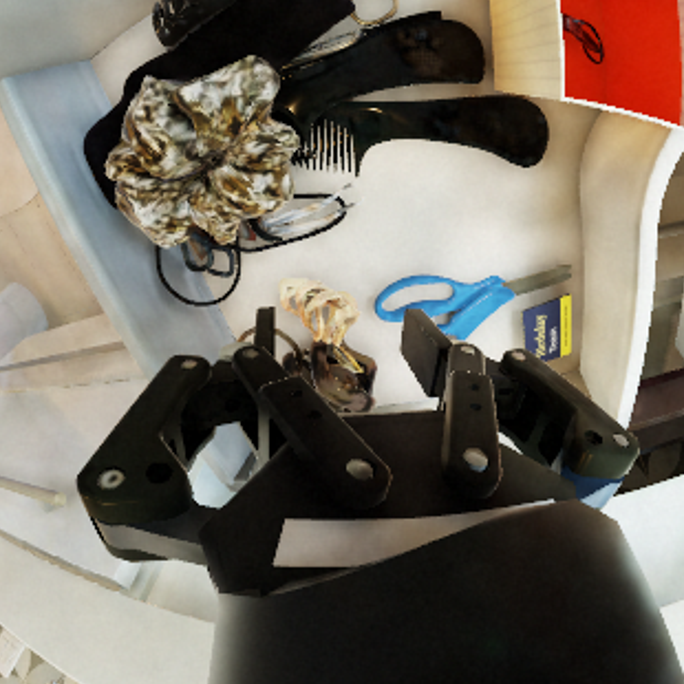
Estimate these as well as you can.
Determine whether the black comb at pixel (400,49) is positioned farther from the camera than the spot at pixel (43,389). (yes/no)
no
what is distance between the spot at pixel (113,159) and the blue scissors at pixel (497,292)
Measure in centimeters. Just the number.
23.0
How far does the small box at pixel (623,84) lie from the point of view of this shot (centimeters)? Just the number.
14.1
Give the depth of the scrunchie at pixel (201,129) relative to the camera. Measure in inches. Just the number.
5.9
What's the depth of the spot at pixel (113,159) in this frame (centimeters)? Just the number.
15.0
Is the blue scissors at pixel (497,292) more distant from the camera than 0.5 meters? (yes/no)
no
